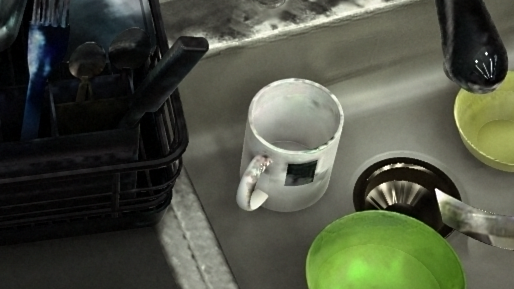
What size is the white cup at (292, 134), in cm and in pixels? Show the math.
Physical size ≈ 12.7 cm
Opposite edges: (282, 211), (300, 79)
Size in the image = √((300 - 282)² + (211 - 79)²) = 133 px
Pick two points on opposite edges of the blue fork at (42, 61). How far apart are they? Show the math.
Physical size ≈ 2.5 cm
Opposite edges: (28, 61), (60, 63)
Size in the image = √((60 - 28)² + (63 - 61)²) = 32 px
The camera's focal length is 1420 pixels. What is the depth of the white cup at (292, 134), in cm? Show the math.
Distance = focal length · physical size / size in the image = 1420 · 12.7 / 133 = 135.6 cm
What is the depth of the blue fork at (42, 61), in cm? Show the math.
Distance = focal length · physical size / size in the image = 1420 · 2.5 / 32 = 110.9 cm
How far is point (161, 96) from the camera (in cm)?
102.4
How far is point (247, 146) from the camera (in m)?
1.301
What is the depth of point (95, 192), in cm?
111.8
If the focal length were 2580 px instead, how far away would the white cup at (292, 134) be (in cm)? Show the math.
Distance = focal length · physical size / size in the image = 2580 · 12.7 / 133 = 246.4 cm
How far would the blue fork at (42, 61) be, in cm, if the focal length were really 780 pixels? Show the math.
Distance = focal length · physical size / size in the image = 780 · 2.5 / 32 = 60.9 cm
